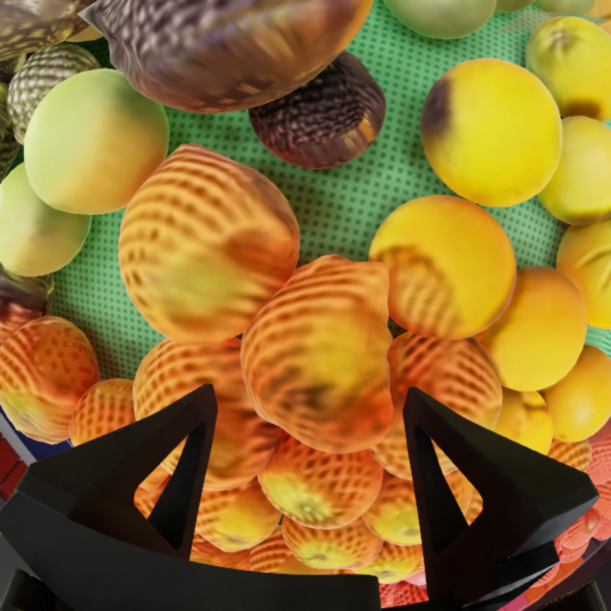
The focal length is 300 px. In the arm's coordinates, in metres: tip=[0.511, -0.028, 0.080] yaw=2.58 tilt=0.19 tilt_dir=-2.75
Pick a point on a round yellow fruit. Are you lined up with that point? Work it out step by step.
Round yellow fruit: at (493, 128)
Where the gripper would land: (298, 334)
Gap right in the picture ≈ 0.073 m
Gap up in the picture ≈ 0.110 m
Picture right, in the arm's axes = (cos(yaw), sin(yaw)) = (cos(2.58), sin(2.58)) = (-0.846, 0.533)
Picture up, in the arm's axes = (-sin(yaw), cos(yaw)) = (-0.533, -0.846)
Move = gap right * picture right + gap up * picture up = 0.073 * (-0.846, 0.533) + 0.110 * (-0.533, -0.846) = (-0.120, -0.054) m
Goal = tip + move = (0.511, -0.028) + (-0.120, -0.054) = (0.391, -0.082) m
Distance to move = sqrt((-0.120)^2 + (-0.054)^2) = 0.132 m
Lined up (within 0.02 m)? 0.132 >= 0.02, so no
